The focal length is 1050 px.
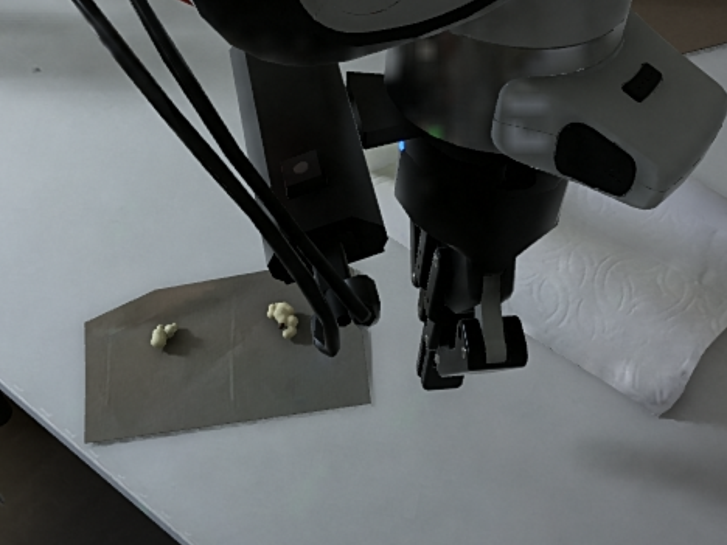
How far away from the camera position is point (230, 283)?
2.128 feet

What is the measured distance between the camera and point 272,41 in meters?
0.306

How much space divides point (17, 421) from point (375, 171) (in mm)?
937

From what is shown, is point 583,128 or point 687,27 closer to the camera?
point 583,128

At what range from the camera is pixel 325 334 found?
1.070ft

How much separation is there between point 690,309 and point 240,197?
1.207 feet

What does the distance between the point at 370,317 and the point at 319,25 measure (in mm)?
91

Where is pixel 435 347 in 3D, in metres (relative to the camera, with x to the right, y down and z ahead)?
(0.035, 0.036, 0.508)

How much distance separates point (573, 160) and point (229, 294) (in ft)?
1.027

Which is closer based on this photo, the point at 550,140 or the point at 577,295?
the point at 550,140

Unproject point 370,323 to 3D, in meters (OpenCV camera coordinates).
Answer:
(0.002, 0.016, 0.331)

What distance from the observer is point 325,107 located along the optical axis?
0.400 meters

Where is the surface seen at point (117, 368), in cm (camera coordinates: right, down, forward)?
(-14.6, 5.7, 61.9)

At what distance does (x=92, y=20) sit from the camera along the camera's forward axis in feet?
1.028

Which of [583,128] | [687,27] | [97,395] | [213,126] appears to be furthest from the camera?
[687,27]

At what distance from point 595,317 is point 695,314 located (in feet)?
0.182

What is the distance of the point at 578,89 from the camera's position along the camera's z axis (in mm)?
371

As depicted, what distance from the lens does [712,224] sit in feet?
2.103

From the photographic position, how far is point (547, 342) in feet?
1.999

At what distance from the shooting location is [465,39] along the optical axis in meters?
0.365

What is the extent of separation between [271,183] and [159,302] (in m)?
0.283

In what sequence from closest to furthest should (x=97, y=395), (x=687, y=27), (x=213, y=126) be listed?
1. (x=213, y=126)
2. (x=97, y=395)
3. (x=687, y=27)

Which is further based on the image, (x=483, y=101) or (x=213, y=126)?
(x=483, y=101)
